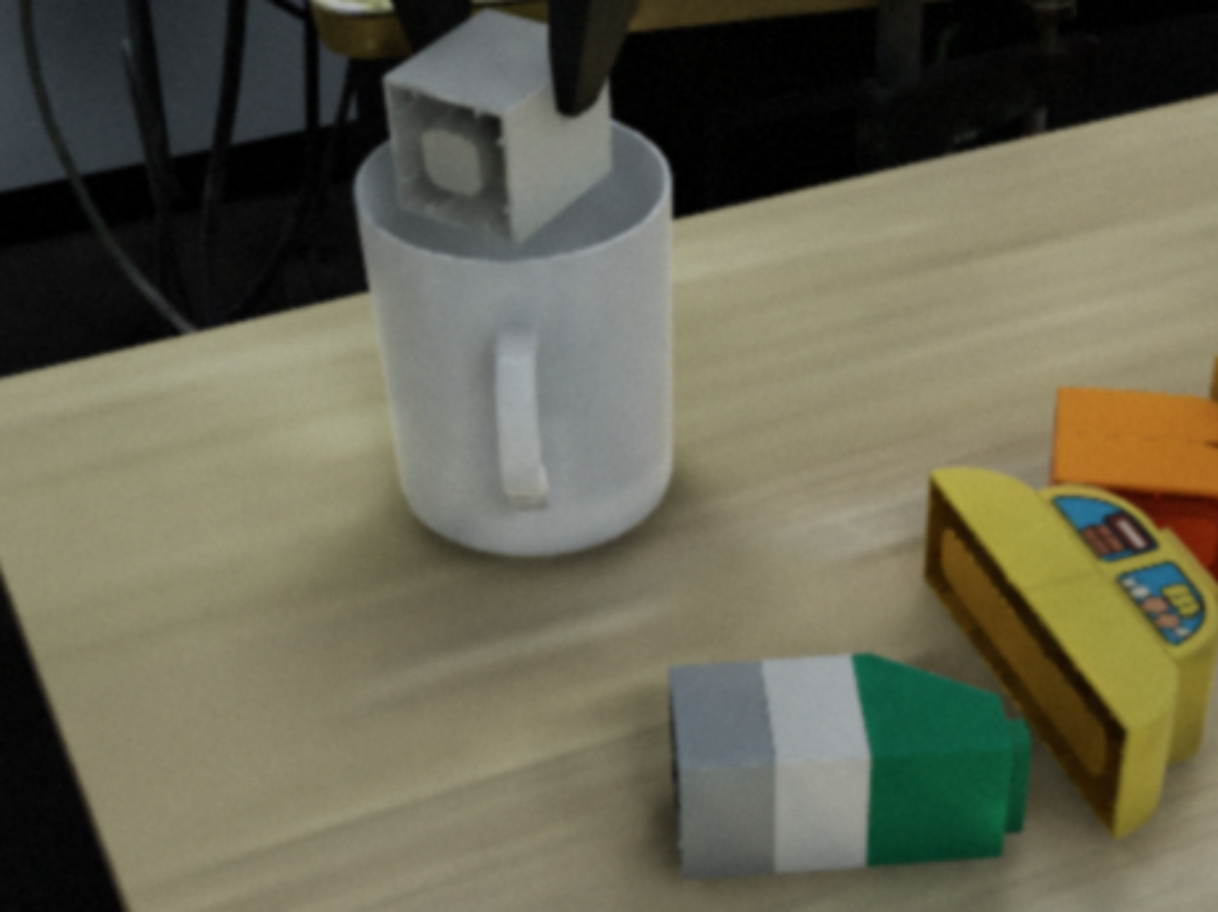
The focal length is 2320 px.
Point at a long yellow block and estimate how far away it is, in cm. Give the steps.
Position in the image: (1071, 554)
Opposite edges: (988, 469), (1195, 753)
Span in pixels = √((1195 - 988)² + (753 - 469)²) = 351 px
True span ≈ 8.2 cm
Depth = focal length · true span / span in pixels = 2320 · 8.2 / 351 = 54.2 cm
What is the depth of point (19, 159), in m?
2.147
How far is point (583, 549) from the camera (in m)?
0.561
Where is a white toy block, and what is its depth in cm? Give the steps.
Position in the image: (478, 117)
Opposite edges: (427, 47), (558, 211)
Span in pixels = √((558 - 427)² + (211 - 47)²) = 210 px
True span ≈ 4.4 cm
Depth = focal length · true span / span in pixels = 2320 · 4.4 / 210 = 48.6 cm
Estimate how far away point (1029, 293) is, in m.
0.650
